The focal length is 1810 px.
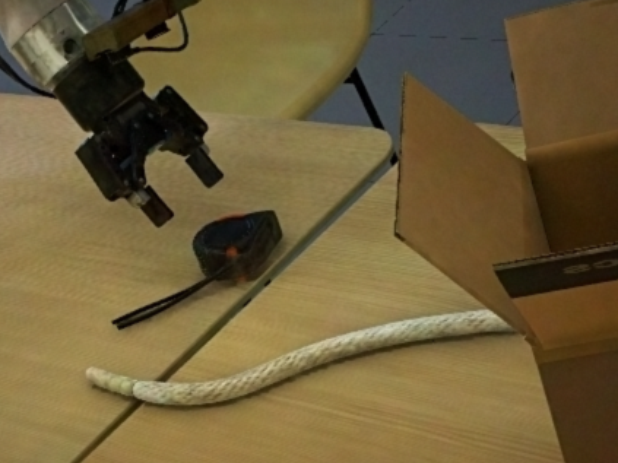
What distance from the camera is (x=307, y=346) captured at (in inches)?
60.17

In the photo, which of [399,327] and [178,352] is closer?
[399,327]

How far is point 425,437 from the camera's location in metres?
1.406

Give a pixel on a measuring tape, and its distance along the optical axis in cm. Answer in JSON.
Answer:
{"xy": [225, 246], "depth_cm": 167.7}

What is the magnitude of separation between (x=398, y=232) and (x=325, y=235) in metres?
0.726

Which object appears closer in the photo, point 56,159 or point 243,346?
point 243,346

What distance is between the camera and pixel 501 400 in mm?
1416

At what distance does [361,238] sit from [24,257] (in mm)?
380

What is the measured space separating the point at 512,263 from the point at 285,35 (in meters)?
1.839

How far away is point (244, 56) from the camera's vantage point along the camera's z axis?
2.738 meters

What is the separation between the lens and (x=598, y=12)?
119.0 centimetres

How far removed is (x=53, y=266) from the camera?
1.816 metres

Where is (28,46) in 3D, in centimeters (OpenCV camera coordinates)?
(-25.8, -17.1, 165.5)

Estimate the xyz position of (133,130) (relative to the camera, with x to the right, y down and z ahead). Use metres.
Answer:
(-0.162, -0.093, 1.668)

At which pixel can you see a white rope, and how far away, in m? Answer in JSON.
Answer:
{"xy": [317, 355], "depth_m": 1.522}

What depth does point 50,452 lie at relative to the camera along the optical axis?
60.61 inches

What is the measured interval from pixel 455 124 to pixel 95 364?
60.0 centimetres

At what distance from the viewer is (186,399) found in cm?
152.9

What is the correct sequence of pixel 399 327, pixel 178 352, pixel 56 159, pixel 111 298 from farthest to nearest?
pixel 56 159
pixel 111 298
pixel 178 352
pixel 399 327
